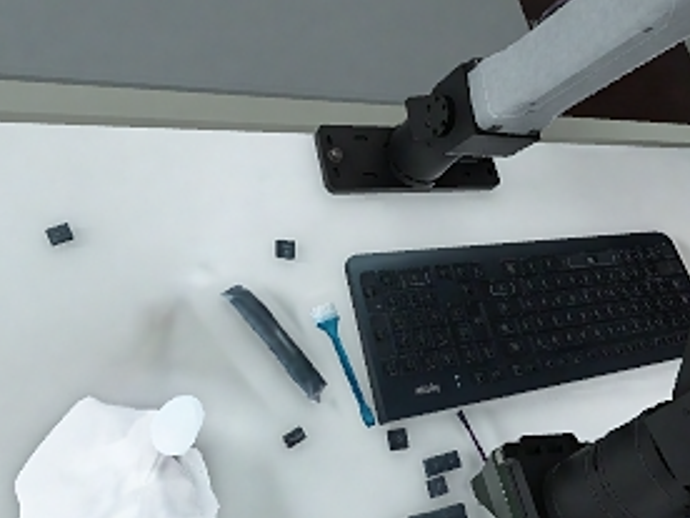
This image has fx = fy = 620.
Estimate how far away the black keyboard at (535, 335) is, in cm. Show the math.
Real size ≈ 14.6 cm
Edges: (515, 243), (547, 389)
Size in pixels = √((547 − 515)² + (389 − 243)²) = 149 px
Distance from the camera = focal length × real size / size in pixels = 620 × 14.6 / 149 = 60.8 cm
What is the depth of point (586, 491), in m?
0.374
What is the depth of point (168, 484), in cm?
39.7
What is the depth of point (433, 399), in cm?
51.4
